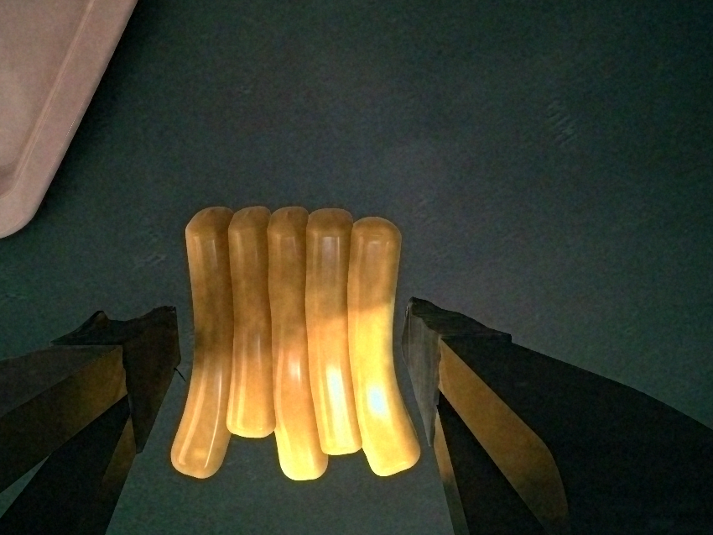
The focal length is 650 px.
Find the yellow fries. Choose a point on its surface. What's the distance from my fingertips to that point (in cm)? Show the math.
Where the fingertips would meet: at (295, 319), depth: about 14.3 cm
Yellow fries: at (330, 322), depth: about 13.1 cm
Ahead = object depth - fingertip depth = 13.1 - 14.3 = -1.2 cm
Right of the fingertips: about 0.8 cm
Down from the fingertips: about 0.0 cm
Total distance = sqrt(ahead^2 + right^2 + down^2) = sqrt((-1.2)^2 + 0.8^2 + 0.0^2) = 1.4 cm
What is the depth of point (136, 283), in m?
0.214
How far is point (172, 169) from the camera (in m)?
0.202
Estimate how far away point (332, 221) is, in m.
0.125
